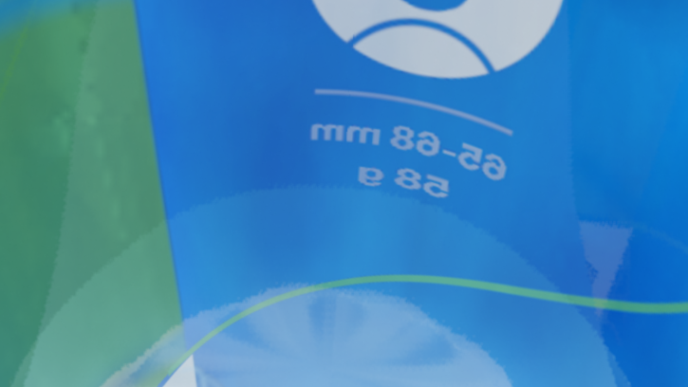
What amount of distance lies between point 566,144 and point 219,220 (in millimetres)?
50

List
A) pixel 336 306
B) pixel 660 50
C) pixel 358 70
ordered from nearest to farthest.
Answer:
pixel 660 50 → pixel 358 70 → pixel 336 306

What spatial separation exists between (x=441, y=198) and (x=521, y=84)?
2.3 cm

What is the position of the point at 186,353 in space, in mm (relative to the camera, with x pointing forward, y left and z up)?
(125, 26, -27)

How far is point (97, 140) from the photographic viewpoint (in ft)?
0.293

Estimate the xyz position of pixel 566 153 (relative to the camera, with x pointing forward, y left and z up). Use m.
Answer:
(0.090, -0.026, 0.005)

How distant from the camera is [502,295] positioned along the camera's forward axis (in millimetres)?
110

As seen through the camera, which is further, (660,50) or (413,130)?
(413,130)

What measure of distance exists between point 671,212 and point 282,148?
0.050 m

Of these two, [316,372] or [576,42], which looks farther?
[316,372]

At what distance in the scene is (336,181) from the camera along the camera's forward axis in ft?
0.359

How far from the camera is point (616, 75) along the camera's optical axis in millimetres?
80

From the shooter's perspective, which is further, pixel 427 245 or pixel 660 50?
pixel 427 245

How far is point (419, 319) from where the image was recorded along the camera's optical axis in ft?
0.408

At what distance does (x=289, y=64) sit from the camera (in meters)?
0.096

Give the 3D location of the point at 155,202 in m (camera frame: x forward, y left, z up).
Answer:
(0.102, 0.026, -0.001)

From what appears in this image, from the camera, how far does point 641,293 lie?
8.6 cm

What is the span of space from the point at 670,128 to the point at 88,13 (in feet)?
0.199

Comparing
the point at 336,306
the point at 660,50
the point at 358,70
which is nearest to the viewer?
the point at 660,50

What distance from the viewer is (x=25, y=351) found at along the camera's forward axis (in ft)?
0.297

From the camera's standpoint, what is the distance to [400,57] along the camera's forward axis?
0.094 m

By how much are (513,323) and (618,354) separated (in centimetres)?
2.0
